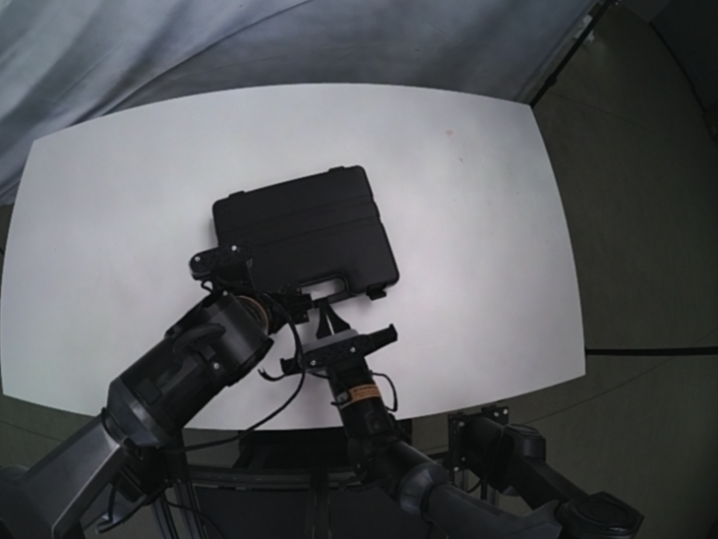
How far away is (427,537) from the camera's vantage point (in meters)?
0.470

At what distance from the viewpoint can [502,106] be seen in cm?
66.3

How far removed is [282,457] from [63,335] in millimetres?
753

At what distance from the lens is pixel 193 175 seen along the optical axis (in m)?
0.538

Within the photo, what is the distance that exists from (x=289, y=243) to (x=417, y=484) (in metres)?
0.372

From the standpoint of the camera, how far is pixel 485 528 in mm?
156

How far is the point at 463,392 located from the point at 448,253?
259 millimetres

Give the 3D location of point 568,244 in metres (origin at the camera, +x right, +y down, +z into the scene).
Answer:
(0.479, -0.058, 0.610)

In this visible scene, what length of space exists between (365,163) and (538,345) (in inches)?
19.69

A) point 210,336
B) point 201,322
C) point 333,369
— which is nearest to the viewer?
point 210,336

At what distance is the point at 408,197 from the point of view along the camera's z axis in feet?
1.899

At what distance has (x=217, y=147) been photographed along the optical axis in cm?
55.4

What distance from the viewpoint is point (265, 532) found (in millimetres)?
450

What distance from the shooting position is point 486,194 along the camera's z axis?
603mm

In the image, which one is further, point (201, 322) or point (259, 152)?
point (259, 152)

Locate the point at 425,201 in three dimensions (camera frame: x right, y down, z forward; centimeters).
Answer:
(12.6, -13.0, 58.2)

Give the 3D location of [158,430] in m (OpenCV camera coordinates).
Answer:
(-0.126, 0.100, 0.152)

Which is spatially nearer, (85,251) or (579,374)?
(85,251)

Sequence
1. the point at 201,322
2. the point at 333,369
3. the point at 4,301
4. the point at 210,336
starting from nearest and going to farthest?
the point at 210,336 → the point at 201,322 → the point at 333,369 → the point at 4,301

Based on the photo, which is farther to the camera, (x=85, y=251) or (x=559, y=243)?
(x=559, y=243)

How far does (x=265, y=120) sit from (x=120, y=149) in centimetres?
34.5

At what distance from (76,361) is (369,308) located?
60.7cm

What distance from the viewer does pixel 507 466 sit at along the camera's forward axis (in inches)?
13.68
